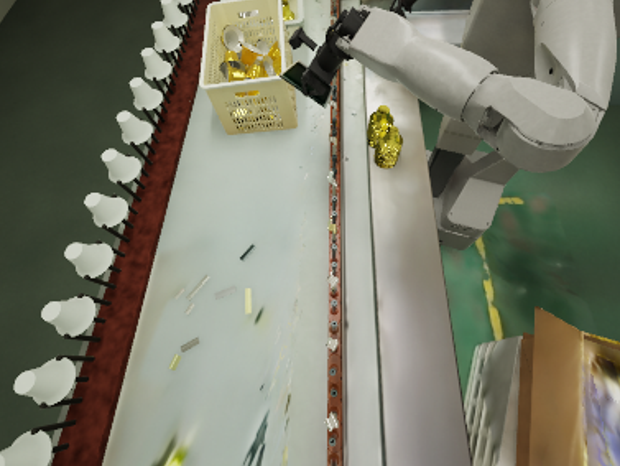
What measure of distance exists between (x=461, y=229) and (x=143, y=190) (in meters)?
1.469

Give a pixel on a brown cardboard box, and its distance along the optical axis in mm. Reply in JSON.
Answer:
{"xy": [555, 427], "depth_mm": 960}

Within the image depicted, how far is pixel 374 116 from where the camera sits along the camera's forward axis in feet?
4.220

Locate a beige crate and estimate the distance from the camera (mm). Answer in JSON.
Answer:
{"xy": [268, 5], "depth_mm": 1206}

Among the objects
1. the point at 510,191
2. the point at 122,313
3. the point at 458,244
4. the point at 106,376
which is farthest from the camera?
the point at 510,191

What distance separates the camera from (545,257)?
1834 mm

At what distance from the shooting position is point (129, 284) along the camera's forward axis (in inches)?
39.86

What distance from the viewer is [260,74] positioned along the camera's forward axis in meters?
1.268

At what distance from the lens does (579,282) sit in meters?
1.769

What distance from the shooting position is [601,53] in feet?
1.524

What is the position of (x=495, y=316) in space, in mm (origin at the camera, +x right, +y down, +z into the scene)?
(1017, 450, 1734)

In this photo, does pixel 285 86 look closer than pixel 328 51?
No

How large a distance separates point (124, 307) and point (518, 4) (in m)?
1.393

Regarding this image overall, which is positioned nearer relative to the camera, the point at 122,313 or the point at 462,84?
the point at 462,84

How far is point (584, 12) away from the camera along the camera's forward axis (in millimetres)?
496

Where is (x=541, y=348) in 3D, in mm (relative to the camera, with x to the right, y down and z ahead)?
(787, 385, 1078)

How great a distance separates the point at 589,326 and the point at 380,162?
1.476 meters

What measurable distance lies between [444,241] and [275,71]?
1.264 metres

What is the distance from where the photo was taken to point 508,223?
1928 mm
